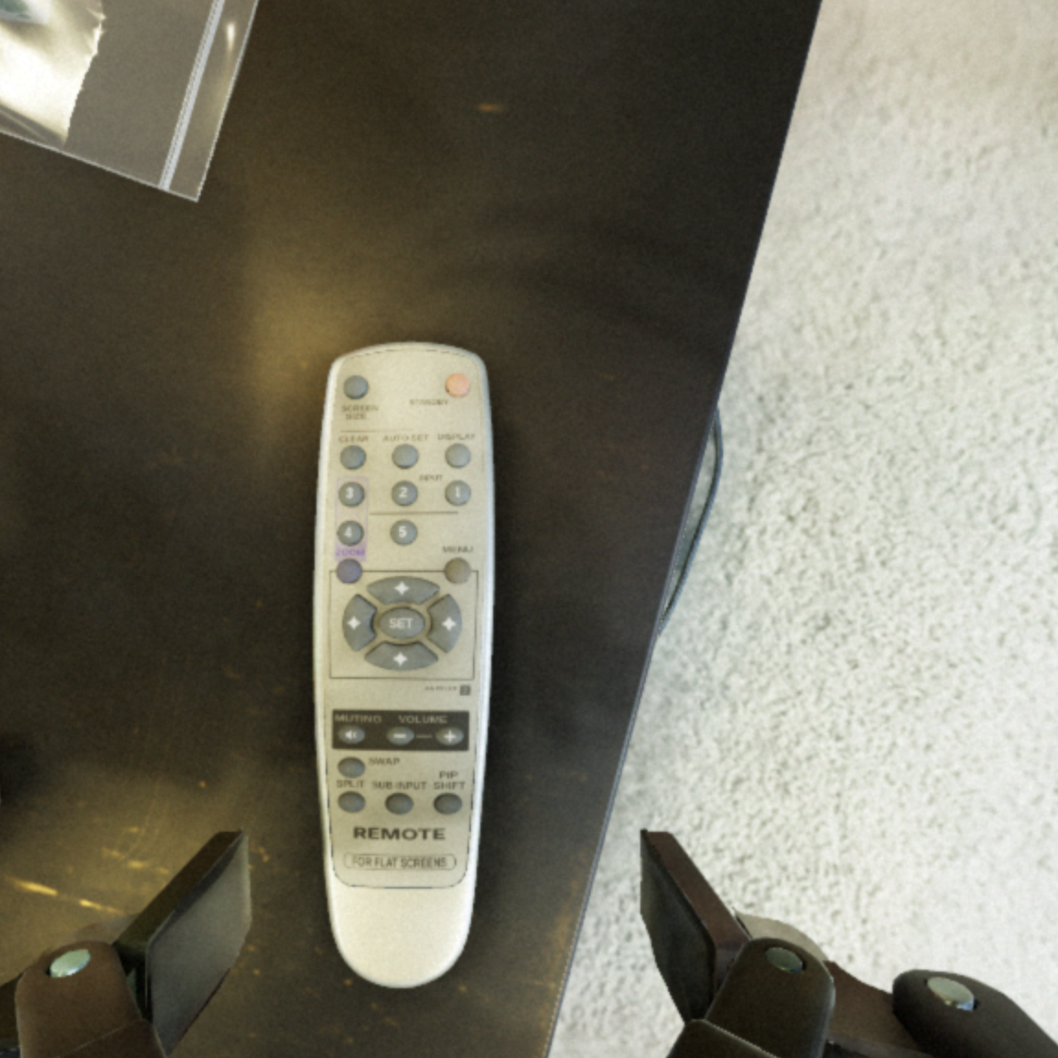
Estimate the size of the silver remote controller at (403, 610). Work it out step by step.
Actual size ~ 16.6 cm
Edge pixels: (396, 987), (409, 342)
Size in the image = sqrt((409 - 396)**2 + (987 - 342)**2) = 645 px
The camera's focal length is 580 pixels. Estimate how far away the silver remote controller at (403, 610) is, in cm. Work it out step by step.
Depth = focal length * actual size / size in the image = 580 * 16.6 / 645 = 14.9 cm
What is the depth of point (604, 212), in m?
0.177
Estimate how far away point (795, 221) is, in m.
0.591
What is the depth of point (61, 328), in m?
0.176
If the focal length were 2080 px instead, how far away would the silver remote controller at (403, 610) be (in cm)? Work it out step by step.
Depth = focal length * actual size / size in the image = 2080 * 16.6 / 645 = 53.5 cm
